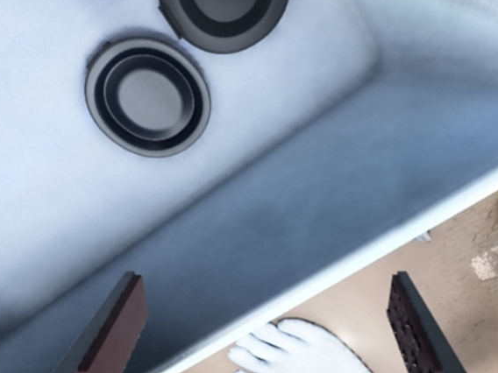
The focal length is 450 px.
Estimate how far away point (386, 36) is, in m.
0.253
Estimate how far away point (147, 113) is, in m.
0.259
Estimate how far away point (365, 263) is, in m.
0.215
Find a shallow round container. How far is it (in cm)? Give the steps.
Location: (140, 80)
Endpoints: (110, 139), (184, 53)
Span in pixels = √((184 - 110)² + (139 - 53)²) = 113 px
Actual span ≈ 6.4 cm
Distance from the camera = focal length × actual span / span in pixels = 450 × 6.4 / 113 = 25.5 cm
